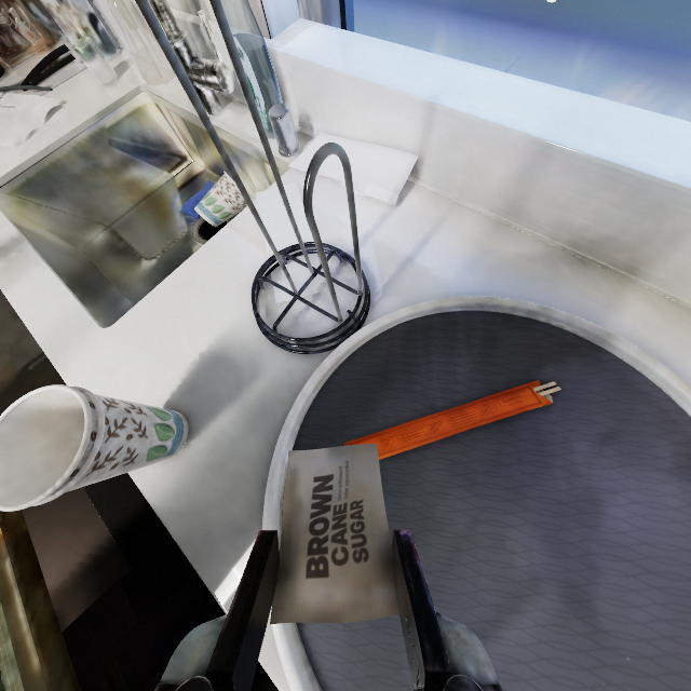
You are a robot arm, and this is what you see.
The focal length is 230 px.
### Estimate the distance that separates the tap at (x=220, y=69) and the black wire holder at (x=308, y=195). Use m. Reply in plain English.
Straight-line distance, the tap at (x=220, y=69) to the black wire holder at (x=308, y=195): 0.552 m.

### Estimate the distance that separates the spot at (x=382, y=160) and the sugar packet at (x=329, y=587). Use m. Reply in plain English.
Straight-line distance, the spot at (x=382, y=160) to the sugar packet at (x=329, y=587): 0.492 m.

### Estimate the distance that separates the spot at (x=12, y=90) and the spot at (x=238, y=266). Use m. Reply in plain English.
Straight-line distance, the spot at (x=12, y=90) to the spot at (x=238, y=266): 0.996 m.

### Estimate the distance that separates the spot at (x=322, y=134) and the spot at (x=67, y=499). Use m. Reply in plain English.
Straight-line distance, the spot at (x=322, y=134) to the spot at (x=67, y=499): 1.846 m.

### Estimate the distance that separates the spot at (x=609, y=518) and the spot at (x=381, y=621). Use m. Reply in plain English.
Straight-line distance, the spot at (x=609, y=518) to the spot at (x=381, y=621): 0.223 m.

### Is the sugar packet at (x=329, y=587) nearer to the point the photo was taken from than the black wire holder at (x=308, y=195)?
yes

